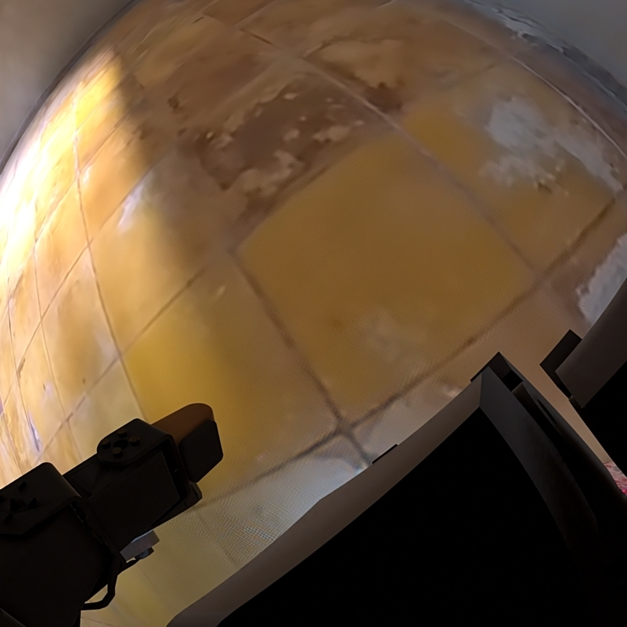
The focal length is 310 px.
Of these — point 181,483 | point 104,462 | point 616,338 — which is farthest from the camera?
point 181,483

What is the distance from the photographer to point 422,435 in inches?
0.82

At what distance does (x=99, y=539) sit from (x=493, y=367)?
5.02 inches

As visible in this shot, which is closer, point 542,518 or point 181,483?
point 542,518

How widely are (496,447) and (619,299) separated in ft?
0.060

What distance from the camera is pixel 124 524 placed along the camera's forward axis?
72mm

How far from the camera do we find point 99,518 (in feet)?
0.209

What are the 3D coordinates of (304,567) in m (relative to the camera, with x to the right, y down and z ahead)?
(-0.001, 0.025, 0.022)

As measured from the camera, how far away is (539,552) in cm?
1.6

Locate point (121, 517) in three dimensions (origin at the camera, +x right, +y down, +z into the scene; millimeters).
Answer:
(-64, 68, 72)

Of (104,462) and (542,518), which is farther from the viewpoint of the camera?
(104,462)

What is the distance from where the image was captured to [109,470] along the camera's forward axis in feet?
0.254

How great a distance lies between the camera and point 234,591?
0.043 feet

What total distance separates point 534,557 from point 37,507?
0.351 ft

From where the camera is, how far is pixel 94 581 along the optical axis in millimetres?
54

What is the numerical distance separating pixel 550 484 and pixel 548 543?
1.2cm

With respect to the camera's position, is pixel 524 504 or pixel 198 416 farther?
pixel 198 416

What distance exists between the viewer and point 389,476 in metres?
0.017

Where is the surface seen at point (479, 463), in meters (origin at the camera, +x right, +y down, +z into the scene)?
(0.017, 0.015, 0.025)

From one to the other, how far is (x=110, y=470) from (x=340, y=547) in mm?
91

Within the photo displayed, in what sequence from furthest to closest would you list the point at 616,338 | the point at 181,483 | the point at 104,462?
the point at 181,483, the point at 104,462, the point at 616,338

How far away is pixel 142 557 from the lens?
0.592ft
